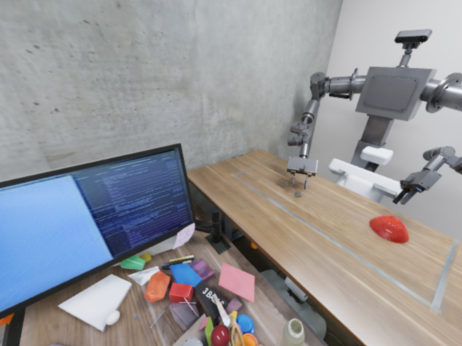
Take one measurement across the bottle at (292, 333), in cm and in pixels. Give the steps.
Actual size ≈ 5.9 cm
Endpoints: (281, 333), (304, 333)
Size in the image = 304 - 281 = 23 px
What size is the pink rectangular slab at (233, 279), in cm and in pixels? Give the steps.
Actual size ≈ 14.0 cm
Endpoints: (220, 273), (254, 289)
Size in the image = √((254 - 220)² + (289 - 273)²) = 38 px
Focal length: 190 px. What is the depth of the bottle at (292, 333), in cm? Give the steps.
Distance = focal length × actual size / size in the image = 190 × 5.9 / 23 = 48.7 cm
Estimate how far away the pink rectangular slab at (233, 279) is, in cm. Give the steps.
Distance = focal length × actual size / size in the image = 190 × 14.0 / 38 = 70.0 cm
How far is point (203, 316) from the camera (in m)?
0.622
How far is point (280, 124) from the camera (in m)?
1.715
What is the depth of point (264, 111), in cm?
152.0
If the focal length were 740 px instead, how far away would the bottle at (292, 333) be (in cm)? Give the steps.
Distance = focal length × actual size / size in the image = 740 × 5.9 / 23 = 189.8 cm
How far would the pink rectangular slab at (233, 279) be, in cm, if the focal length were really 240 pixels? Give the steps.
Distance = focal length × actual size / size in the image = 240 × 14.0 / 38 = 88.4 cm
